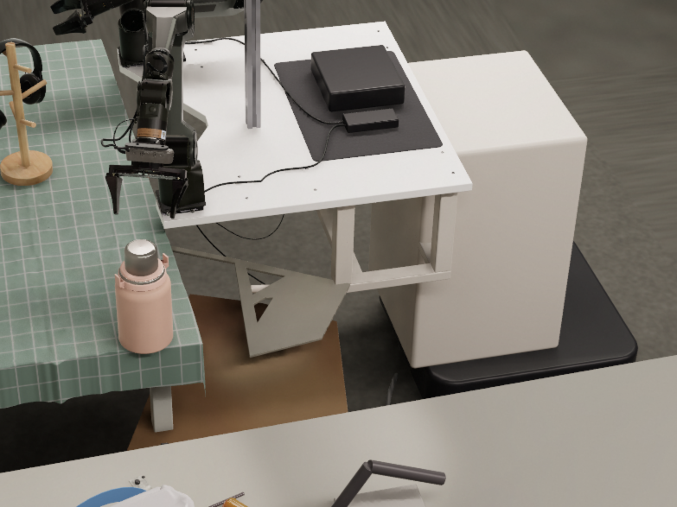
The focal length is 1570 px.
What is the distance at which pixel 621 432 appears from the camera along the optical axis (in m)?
2.811

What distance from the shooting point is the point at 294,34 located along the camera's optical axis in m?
3.882

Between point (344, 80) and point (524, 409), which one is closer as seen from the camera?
point (524, 409)

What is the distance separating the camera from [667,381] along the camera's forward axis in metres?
2.924

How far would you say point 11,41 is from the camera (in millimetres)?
3342

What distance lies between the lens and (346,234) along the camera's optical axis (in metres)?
3.446

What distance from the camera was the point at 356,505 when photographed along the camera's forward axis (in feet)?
8.622

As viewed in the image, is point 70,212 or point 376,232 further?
point 376,232

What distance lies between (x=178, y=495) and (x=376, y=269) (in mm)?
1977

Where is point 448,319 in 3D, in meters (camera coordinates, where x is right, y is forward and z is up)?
(0.267, 3.829, -0.160)

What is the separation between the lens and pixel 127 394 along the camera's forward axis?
4.028 m

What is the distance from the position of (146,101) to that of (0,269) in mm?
534

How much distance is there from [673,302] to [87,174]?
1768 millimetres

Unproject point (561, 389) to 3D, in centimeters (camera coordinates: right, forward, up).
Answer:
(41.0, 289.7, -25.1)

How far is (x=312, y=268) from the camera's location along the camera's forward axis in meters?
4.472

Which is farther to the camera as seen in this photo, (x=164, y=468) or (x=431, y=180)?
(x=431, y=180)

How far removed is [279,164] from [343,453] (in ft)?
2.923
